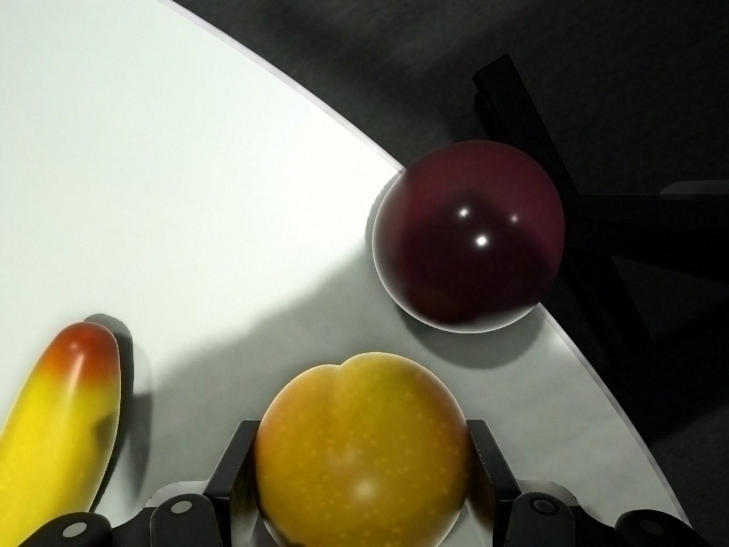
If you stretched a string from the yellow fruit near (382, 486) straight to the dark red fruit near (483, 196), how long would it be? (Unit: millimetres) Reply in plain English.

The estimated distance from the dark red fruit near (483, 196) to the yellow fruit near (382, 486) is 70 millimeters.

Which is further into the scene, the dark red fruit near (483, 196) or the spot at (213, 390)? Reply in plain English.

Of the dark red fruit near (483, 196) and the spot at (213, 390), the one farther from the camera is the spot at (213, 390).

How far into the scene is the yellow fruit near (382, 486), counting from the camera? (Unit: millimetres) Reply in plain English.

Judging by eye, the yellow fruit near (382, 486) is 103 millimeters from the camera.

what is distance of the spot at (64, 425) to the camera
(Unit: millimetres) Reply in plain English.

The range from the camera to the spot at (64, 425) is 136 millimeters.

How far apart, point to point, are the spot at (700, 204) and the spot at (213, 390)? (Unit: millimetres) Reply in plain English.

The straight-line distance between the spot at (700, 204) and the spot at (213, 390) is 541 millimeters.

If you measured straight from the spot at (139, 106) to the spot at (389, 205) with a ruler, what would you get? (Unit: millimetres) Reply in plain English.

The spot at (139, 106) and the spot at (389, 205) are 91 millimeters apart.

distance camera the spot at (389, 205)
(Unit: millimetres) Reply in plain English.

The camera is separated from the spot at (389, 205) by 121 millimeters.

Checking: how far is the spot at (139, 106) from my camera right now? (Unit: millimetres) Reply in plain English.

Judging by eye, the spot at (139, 106) is 147 millimeters from the camera.

